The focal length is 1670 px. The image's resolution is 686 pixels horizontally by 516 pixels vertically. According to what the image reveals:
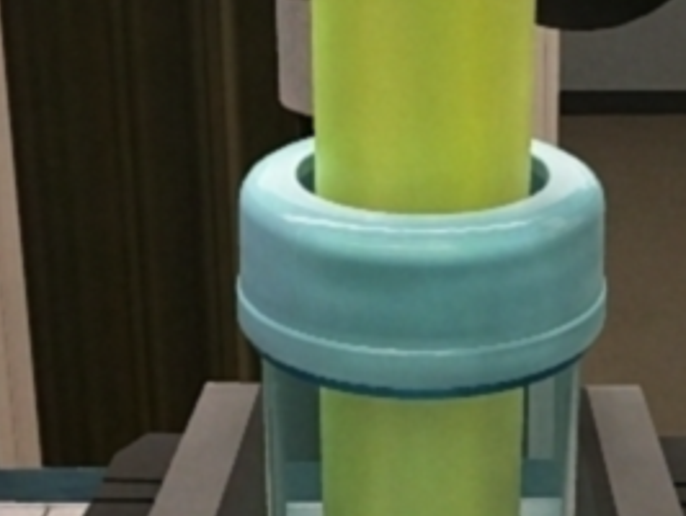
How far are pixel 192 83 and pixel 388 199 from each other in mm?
1352

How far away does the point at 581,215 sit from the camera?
13.0 centimetres

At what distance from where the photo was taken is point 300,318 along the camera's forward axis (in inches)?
5.11

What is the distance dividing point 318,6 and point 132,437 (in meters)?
1.433

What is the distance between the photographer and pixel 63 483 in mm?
1165

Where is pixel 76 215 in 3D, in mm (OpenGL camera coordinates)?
(-229, 36, -1473)

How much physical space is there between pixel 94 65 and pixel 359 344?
52.83 inches

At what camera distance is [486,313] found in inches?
4.98

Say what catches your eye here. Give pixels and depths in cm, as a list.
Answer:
- blue tube toy [450, 323]: 12.6 cm

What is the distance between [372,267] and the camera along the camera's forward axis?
0.411 feet

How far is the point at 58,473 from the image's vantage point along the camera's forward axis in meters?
1.182

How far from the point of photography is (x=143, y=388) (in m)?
1.530

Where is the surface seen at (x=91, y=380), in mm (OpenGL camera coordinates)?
(-223, -110, -1517)

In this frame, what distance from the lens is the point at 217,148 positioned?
58.57 inches
